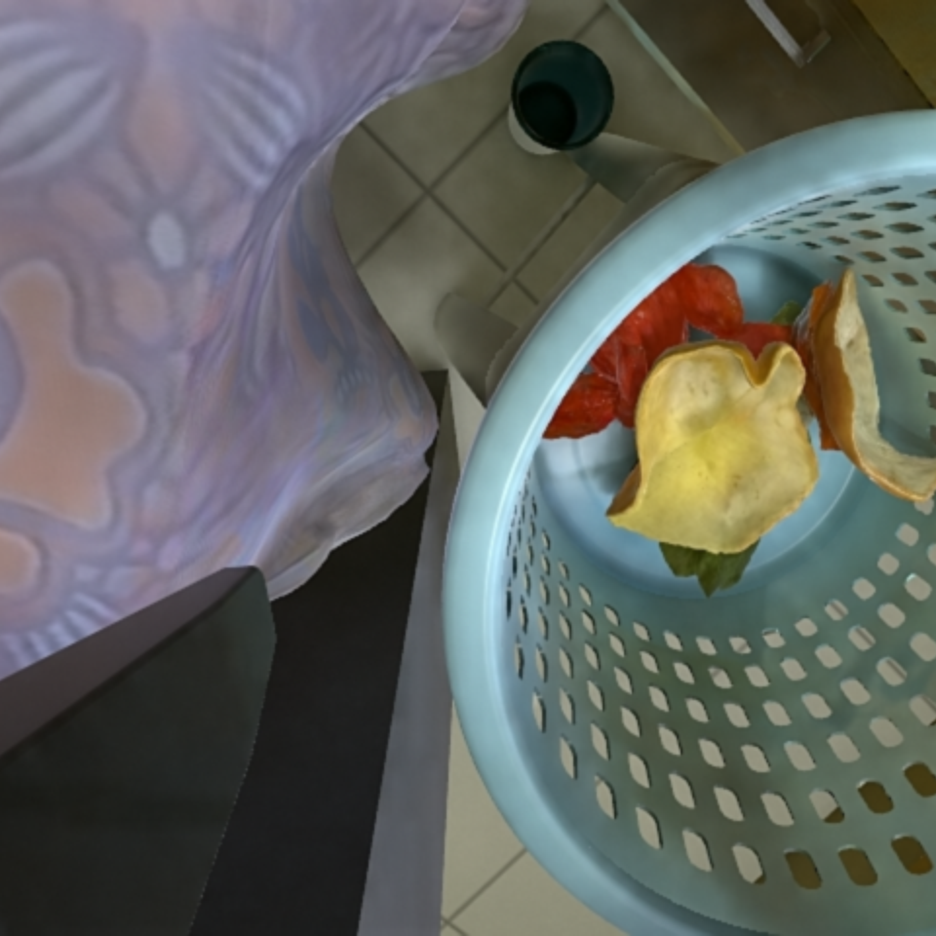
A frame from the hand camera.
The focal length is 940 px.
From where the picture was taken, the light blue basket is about 0.25 m away.
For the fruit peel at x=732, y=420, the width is 0.09 m.
